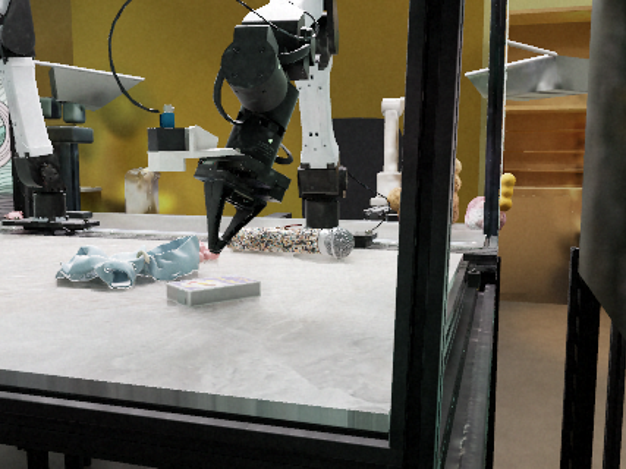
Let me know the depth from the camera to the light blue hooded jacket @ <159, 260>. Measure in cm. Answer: Around 79.4 cm
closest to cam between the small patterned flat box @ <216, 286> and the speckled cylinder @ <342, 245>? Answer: The small patterned flat box
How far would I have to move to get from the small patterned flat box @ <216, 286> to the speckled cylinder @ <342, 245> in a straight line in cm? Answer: Around 32.4 cm
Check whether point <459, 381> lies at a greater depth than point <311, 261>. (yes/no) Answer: No
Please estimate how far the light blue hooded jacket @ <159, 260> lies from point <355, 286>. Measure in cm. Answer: Around 25.5 cm
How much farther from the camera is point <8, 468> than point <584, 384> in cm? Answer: Around 57.8 cm
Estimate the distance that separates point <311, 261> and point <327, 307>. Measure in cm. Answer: Around 30.3 cm
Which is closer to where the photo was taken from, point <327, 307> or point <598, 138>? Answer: Point <327, 307>
